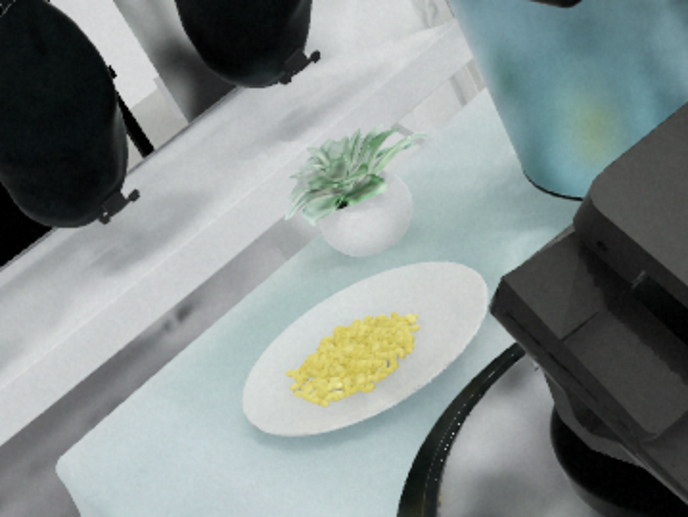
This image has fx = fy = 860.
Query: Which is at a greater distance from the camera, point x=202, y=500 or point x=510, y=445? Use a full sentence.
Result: In terms of distance to the camera, between point x=202, y=500 and point x=510, y=445 the larger belongs to point x=202, y=500.
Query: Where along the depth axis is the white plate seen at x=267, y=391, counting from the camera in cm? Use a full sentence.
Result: The depth of the white plate seen at x=267, y=391 is 50.6 cm.
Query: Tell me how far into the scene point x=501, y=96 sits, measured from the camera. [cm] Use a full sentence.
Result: The distance from the camera to point x=501, y=96 is 49.5 cm.
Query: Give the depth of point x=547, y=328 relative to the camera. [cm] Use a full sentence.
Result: The camera sees point x=547, y=328 at a depth of 19.1 cm.
